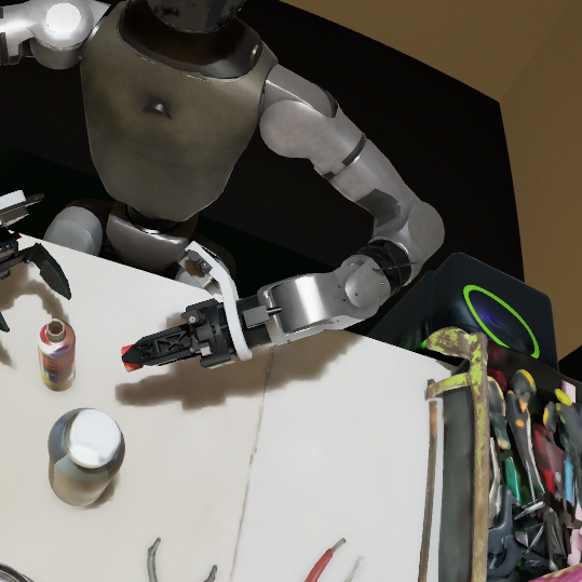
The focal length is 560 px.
How far back from the lens is the oil bottle at (61, 344)? Use a full sentence.
Relative to the camera, the oil bottle at (61, 344) sits at a depth of 22.2 inches.
Depth to the surface at (367, 227), please. Tell me briefly.
The camera depth at the surface at (367, 227) is 82.0 inches.
the surface at (450, 414) further from lens than the surface at (313, 125)
Yes or no?
yes
Which is more close to camera, the surface at (24, 81) or the surface at (72, 351)? Use a full sentence.
Of the surface at (24, 81) and the surface at (72, 351), the camera is closer to the surface at (72, 351).
is the surface at (73, 83) more distant from the lens than the surface at (457, 291)
Yes or no?
yes
In the actual world, the oil bottle at (61, 344) is how far from the surface at (72, 351)? Use a full sentence.
The straight-line distance between the oil bottle at (61, 344) and the surface at (72, 351) is 0.9 inches.
